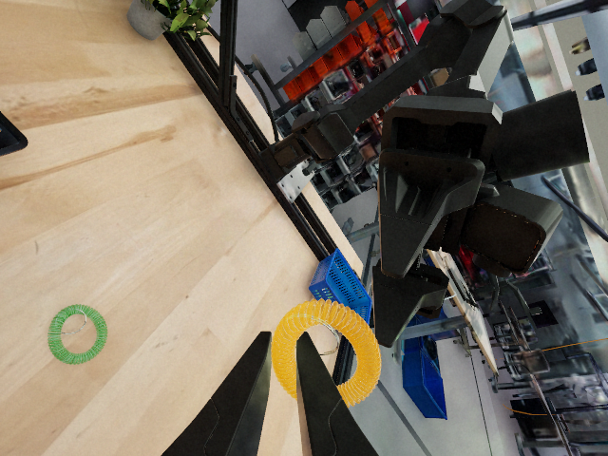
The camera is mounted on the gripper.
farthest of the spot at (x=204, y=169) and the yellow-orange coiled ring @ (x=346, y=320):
The spot at (x=204, y=169).
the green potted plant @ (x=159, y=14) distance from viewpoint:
451 mm.
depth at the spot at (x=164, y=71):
494 mm.
